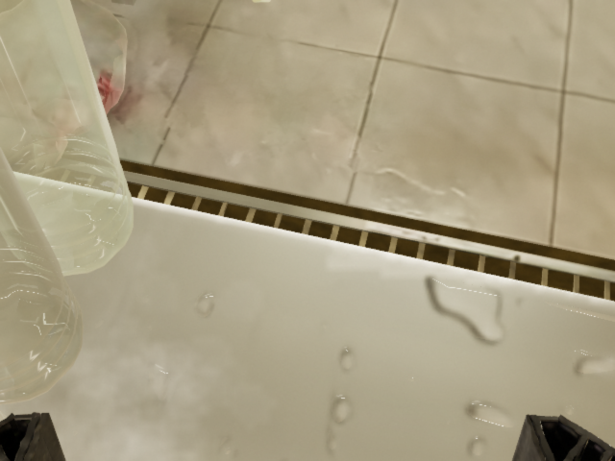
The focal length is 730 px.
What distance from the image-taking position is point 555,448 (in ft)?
0.40

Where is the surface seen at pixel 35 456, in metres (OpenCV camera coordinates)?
(-0.042, 0.035, 0.112)

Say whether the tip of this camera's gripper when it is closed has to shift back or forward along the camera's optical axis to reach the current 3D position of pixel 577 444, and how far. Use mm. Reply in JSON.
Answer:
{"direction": "back", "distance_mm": 19}

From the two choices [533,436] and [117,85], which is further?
[117,85]

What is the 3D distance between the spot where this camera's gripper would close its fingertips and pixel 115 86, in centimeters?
146.7

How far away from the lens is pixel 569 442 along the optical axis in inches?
4.62

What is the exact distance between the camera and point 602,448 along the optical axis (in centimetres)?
11.3

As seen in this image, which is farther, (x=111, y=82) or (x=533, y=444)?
(x=111, y=82)

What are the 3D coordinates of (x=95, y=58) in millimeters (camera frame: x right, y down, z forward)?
(-422, -343, 1453)

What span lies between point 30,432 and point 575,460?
0.278 ft

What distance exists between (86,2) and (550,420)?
5.275 ft

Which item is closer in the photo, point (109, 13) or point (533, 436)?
point (533, 436)

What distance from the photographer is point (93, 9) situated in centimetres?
152.8

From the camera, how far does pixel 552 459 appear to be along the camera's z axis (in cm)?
11.1

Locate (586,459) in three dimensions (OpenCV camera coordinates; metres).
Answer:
(0.045, 0.037, 0.117)

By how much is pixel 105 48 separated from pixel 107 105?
0.11m

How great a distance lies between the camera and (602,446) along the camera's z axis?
11.3 centimetres

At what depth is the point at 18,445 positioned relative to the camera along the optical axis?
120 millimetres

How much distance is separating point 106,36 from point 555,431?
149.8cm

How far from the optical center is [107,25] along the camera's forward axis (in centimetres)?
150.2

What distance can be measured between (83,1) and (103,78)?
0.21 metres

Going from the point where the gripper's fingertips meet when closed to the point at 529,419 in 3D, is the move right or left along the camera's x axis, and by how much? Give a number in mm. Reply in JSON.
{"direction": "right", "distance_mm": 39}

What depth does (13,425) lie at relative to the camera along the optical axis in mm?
117

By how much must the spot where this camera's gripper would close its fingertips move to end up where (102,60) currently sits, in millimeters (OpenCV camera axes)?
(-407, -375, 1326)
